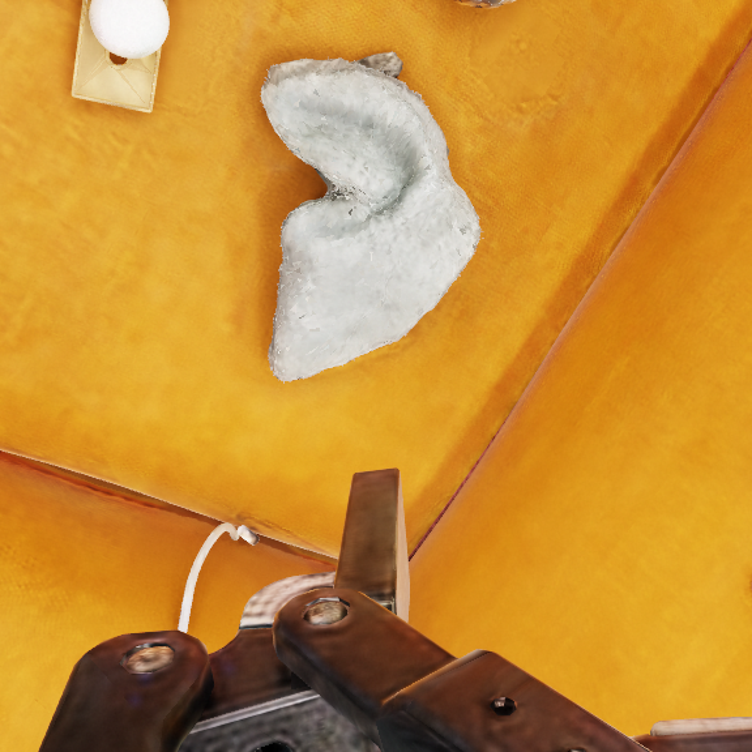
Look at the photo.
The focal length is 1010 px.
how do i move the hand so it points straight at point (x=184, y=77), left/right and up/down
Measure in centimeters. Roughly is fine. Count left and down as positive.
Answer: 17, -4
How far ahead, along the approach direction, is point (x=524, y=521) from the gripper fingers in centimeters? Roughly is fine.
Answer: 37
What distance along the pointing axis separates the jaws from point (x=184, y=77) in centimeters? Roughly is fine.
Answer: 41
